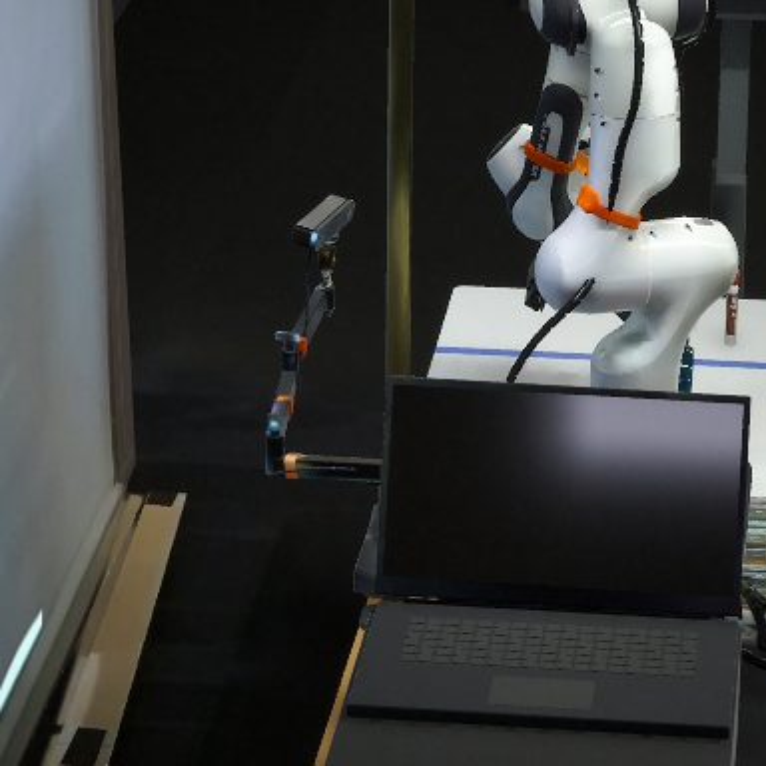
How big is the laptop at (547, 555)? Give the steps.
Physical span ≈ 41.0 cm
Opposite edges: (377, 546), (741, 567)
Apparent span = √((741 - 377)² + (567 - 546)²) = 365 px
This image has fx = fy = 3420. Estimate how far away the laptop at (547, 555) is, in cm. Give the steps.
Distance = focal length × physical span / apparent span = 3420 × 41.0 / 365 = 384.2 cm
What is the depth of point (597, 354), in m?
4.232
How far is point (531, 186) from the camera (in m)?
4.435
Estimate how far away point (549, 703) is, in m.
3.632
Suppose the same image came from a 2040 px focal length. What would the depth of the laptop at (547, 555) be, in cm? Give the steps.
Distance = focal length × physical span / apparent span = 2040 × 41.0 / 365 = 229.2 cm
